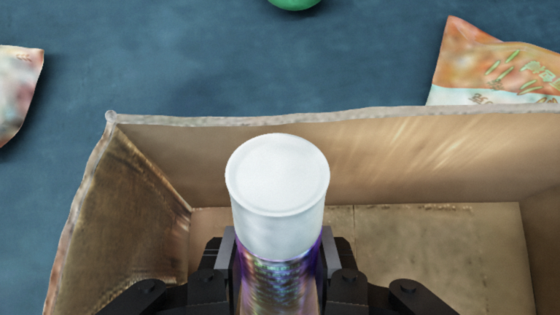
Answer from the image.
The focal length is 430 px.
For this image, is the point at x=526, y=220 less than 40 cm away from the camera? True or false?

true

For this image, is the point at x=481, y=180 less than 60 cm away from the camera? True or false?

true

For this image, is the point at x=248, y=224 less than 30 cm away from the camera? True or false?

true

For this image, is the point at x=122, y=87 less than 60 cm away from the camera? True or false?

true

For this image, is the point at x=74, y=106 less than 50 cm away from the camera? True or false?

true

